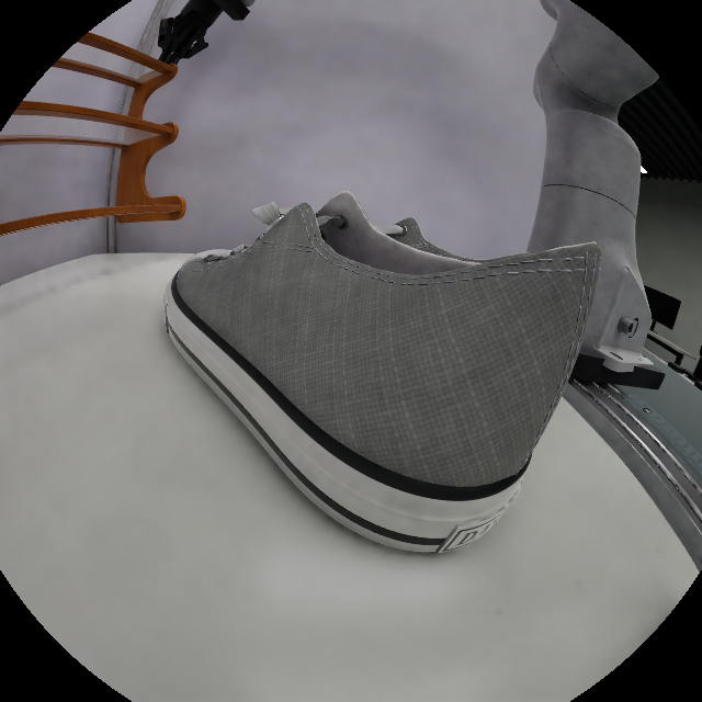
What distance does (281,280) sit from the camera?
0.288 feet

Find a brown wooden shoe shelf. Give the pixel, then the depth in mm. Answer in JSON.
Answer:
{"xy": [147, 138], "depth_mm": 300}

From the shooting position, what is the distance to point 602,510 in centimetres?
6.7

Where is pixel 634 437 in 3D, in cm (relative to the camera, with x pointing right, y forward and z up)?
(19.5, 12.0, -5.9)

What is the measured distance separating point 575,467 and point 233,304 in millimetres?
154

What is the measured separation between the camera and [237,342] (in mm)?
89

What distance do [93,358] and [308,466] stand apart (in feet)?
0.444

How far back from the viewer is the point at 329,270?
0.275 feet

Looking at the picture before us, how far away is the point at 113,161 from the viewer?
0.374 metres

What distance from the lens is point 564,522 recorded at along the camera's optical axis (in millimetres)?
65

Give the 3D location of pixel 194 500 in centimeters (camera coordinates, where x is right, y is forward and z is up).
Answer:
(-4.2, 6.2, -4.1)

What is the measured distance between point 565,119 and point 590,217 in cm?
10.6

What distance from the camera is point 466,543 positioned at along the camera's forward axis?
56mm

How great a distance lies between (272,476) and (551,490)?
0.325 ft

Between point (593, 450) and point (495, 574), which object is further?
point (593, 450)

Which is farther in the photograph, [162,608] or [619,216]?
[619,216]

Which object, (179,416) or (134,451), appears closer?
(134,451)

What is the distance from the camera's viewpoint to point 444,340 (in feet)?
0.169
